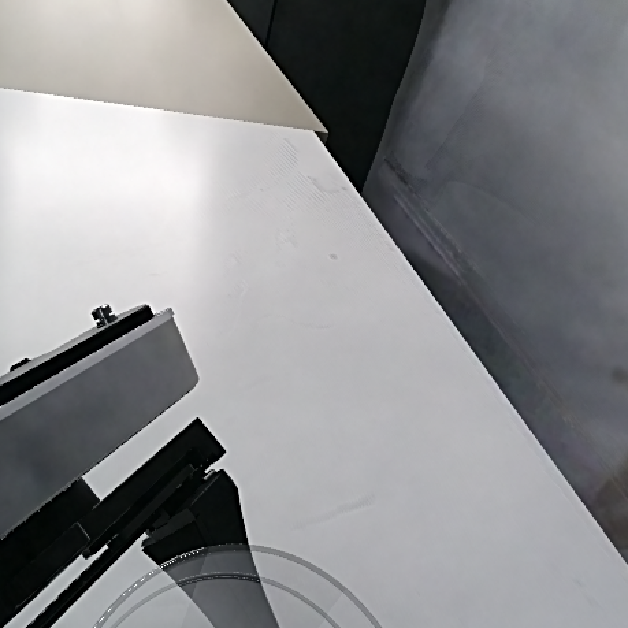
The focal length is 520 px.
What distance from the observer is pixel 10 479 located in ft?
0.328

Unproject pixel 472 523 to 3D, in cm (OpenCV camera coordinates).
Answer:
(10.2, 13.6, 36.4)

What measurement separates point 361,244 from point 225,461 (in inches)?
13.27

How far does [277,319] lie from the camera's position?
460mm

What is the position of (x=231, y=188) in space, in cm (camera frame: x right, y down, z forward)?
(-10.3, -15.6, 62.0)

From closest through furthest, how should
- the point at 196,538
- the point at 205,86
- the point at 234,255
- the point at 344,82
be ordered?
1. the point at 196,538
2. the point at 234,255
3. the point at 205,86
4. the point at 344,82

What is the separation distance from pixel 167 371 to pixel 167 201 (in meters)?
0.461

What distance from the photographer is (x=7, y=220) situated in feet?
1.487

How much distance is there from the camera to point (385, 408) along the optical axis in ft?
1.372

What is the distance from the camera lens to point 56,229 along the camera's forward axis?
46.5cm

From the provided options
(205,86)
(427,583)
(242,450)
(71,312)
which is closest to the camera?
(427,583)

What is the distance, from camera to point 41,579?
13.3cm

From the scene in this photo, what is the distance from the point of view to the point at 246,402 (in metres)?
0.381

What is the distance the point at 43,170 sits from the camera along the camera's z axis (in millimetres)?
533

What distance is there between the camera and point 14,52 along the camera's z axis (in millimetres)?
769

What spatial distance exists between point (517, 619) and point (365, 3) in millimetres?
1712

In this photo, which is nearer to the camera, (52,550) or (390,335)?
(52,550)

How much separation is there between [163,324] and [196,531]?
8.5 centimetres

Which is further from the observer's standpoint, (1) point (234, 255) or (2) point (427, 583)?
(1) point (234, 255)

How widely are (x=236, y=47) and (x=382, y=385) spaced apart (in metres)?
1.005

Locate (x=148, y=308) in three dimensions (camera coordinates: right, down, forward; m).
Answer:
(-0.046, -0.002, 0.140)

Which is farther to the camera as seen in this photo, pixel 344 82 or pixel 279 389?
pixel 344 82

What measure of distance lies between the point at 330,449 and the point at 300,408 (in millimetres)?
38
